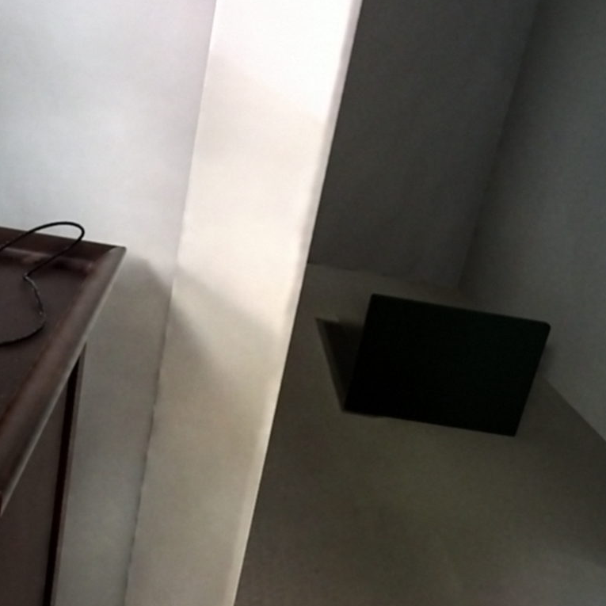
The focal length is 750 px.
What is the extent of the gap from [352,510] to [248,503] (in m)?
0.85

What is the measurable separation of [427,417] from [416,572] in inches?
27.98

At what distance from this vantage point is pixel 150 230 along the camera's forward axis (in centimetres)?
75.0

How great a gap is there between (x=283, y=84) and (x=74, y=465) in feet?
1.54

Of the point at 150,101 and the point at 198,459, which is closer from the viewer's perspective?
the point at 150,101

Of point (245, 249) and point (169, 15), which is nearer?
point (169, 15)

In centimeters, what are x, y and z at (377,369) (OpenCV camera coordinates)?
(20.1, 18.3, 209.4)

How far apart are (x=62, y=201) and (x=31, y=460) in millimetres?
286

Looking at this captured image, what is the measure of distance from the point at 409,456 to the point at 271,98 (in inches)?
55.16

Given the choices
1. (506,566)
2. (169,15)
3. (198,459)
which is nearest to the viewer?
(169,15)

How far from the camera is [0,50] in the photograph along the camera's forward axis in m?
0.68

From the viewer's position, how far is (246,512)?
843 millimetres

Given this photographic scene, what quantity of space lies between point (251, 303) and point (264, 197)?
0.357 feet

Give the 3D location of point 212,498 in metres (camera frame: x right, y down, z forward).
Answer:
(-0.101, 0.219, 0.833)

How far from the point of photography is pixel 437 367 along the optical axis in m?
2.11

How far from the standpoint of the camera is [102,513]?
2.780 feet

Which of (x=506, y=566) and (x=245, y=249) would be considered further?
(x=506, y=566)

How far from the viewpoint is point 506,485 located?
6.275 feet

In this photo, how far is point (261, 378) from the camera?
0.79m

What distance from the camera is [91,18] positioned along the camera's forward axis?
26.85 inches

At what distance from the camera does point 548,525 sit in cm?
177.0

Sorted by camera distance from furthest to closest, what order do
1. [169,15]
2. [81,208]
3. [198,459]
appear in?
[198,459]
[81,208]
[169,15]

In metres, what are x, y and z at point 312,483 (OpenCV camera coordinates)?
(0.020, 0.410, 1.713)
